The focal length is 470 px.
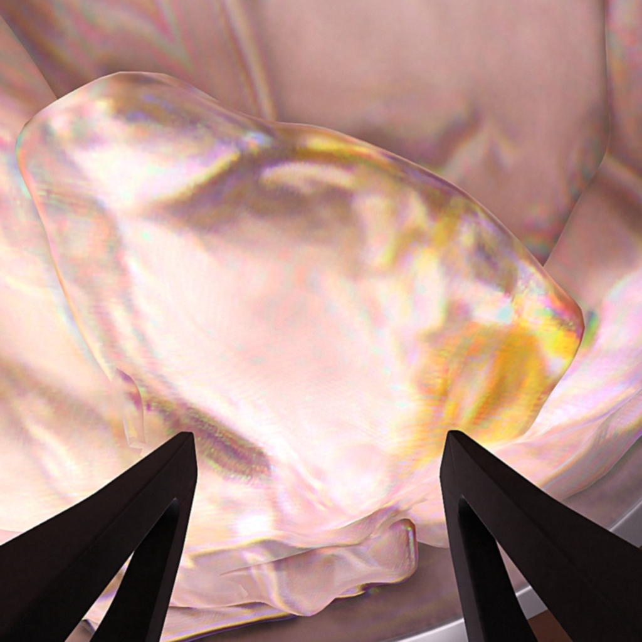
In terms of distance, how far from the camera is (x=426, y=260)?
93 mm

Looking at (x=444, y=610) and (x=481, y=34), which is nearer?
(x=481, y=34)

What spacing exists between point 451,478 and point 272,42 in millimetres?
111

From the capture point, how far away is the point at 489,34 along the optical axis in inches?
4.37

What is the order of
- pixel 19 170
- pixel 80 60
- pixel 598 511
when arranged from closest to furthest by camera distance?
pixel 19 170
pixel 80 60
pixel 598 511

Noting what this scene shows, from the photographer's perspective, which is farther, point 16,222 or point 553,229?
point 553,229

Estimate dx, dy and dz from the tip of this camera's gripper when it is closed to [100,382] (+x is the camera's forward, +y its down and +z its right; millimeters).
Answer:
(0, -16, -52)

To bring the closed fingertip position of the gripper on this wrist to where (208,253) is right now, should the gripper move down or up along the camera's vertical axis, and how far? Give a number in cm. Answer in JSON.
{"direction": "up", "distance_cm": 4.5}

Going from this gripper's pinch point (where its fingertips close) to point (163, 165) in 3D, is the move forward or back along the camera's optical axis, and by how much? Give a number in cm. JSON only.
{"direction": "back", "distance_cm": 1.9}

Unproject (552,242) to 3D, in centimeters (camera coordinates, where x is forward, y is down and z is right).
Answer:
(13.0, -2.2, 6.4)

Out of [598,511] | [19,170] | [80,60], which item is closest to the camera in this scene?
[19,170]

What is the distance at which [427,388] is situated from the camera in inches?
4.11

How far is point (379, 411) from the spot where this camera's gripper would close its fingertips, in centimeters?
1.7

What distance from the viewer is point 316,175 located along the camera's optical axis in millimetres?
97

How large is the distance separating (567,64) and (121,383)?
13.4cm

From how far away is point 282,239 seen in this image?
0.316 ft

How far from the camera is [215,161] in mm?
96

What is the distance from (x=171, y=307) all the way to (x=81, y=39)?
65 millimetres

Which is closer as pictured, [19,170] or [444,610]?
[19,170]

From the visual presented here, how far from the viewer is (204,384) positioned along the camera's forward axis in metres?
0.122

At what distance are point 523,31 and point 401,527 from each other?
0.160 metres

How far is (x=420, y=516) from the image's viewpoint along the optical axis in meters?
0.178

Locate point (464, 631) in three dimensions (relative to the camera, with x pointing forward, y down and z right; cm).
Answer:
(18.7, 12.3, 5.7)

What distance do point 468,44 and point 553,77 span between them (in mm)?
24

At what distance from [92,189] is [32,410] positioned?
54mm

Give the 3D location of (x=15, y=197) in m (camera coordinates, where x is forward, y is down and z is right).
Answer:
(0.089, -0.023, -0.058)

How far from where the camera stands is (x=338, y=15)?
0.113 metres
